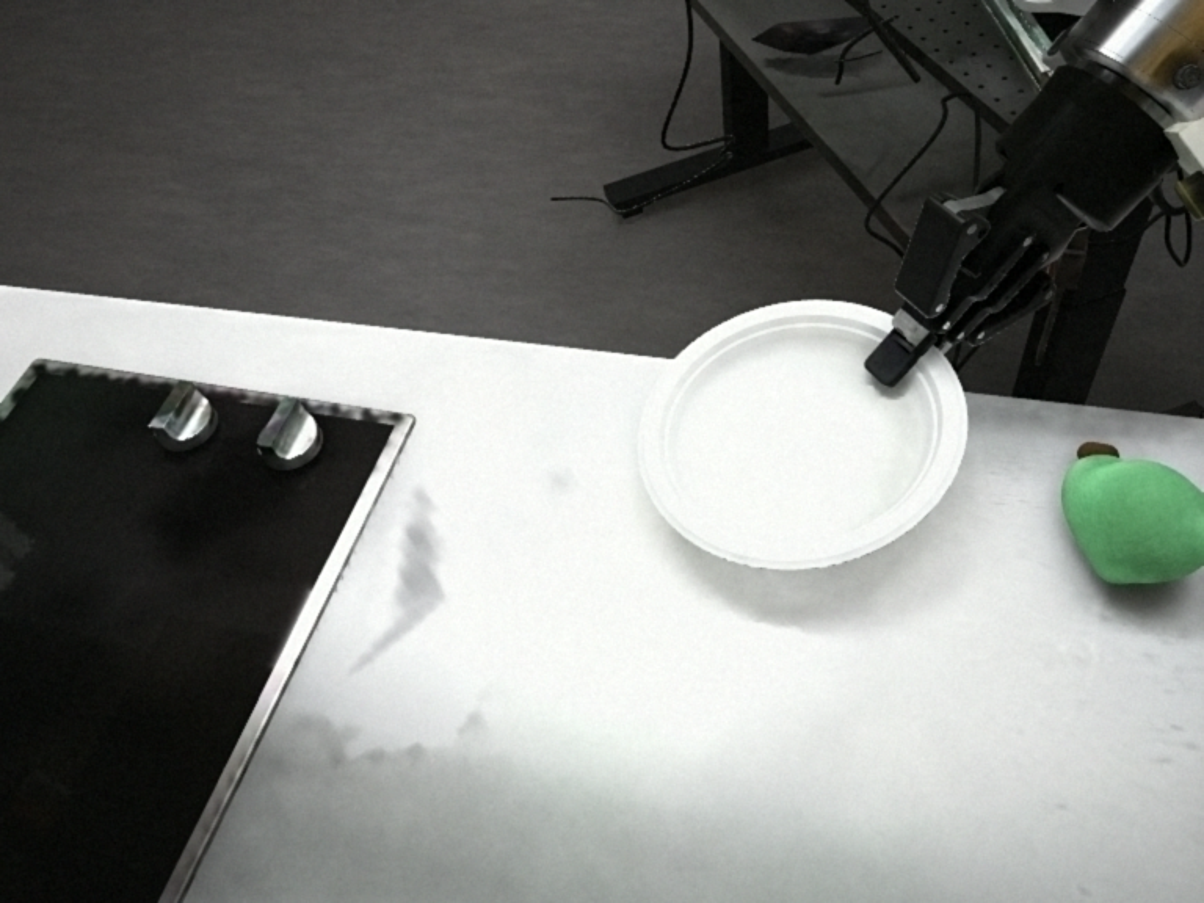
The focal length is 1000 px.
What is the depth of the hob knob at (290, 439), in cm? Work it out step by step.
True size: about 4.1 cm
Edge pixels: (271, 468), (308, 413)
Size in pixels = sqrt((308 - 271)^2 + (468 - 413)^2) = 66 px
Depth = focal length * true size / size in pixels = 1000 * 4.1 / 66 = 62.1 cm
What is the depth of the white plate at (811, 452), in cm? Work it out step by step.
True size: about 17.4 cm
Edge pixels: (638, 435), (967, 435)
Size in pixels = 967 - 638 = 329 px
Depth = focal length * true size / size in pixels = 1000 * 17.4 / 329 = 52.9 cm
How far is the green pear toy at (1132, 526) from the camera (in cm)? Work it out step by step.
True size: about 5.9 cm
Edge pixels: (1132, 459), (1132, 582)
Size in pixels = 582 - 459 = 123 px
Depth = focal length * true size / size in pixels = 1000 * 5.9 / 123 = 48.0 cm
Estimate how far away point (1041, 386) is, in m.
1.235
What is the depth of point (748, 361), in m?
0.592
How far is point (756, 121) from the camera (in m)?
1.982
